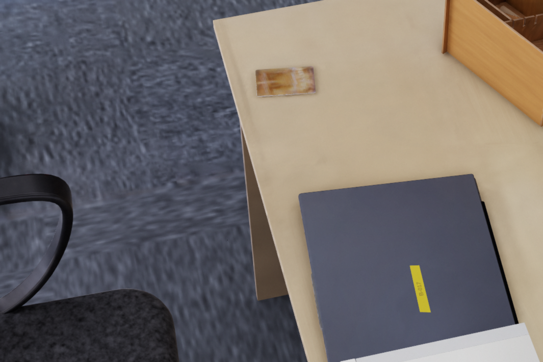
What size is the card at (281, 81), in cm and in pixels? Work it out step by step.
Actual size ≈ 8.5 cm
Edge pixels: (256, 83), (314, 79)
Size in pixels = √((314 − 256)² + (83 − 79)²) = 58 px
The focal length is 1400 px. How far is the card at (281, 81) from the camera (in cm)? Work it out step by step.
Distance from the camera = focal length × actual size ÷ size in pixels = 1400 × 8.5 ÷ 58 = 205.2 cm
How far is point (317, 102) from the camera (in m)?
2.030
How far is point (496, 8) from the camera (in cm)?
197.0
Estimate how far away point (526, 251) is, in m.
1.857
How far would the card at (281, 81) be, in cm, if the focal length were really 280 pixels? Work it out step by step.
Distance from the camera = focal length × actual size ÷ size in pixels = 280 × 8.5 ÷ 58 = 41.0 cm
